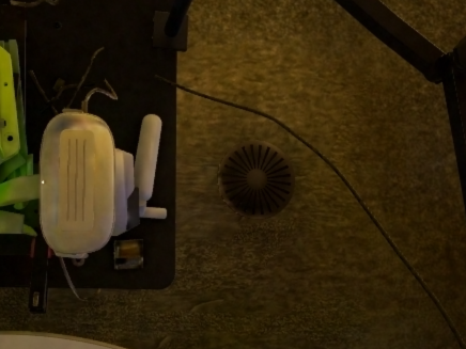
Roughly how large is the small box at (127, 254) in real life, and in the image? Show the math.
Physical size ≈ 4.3 cm
Edge pixels: (114, 254), (143, 254)
Apparent size = 143 - 114 = 29 px
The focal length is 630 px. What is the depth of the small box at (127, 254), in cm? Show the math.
Depth = focal length * physical size / apparent size = 630 * 4.3 / 29 = 93.4 cm
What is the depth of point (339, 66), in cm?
183.8
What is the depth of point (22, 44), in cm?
96.2
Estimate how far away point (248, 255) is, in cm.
173.2
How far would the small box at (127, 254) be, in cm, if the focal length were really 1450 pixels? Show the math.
Depth = focal length * physical size / apparent size = 1450 * 4.3 / 29 = 215.0 cm
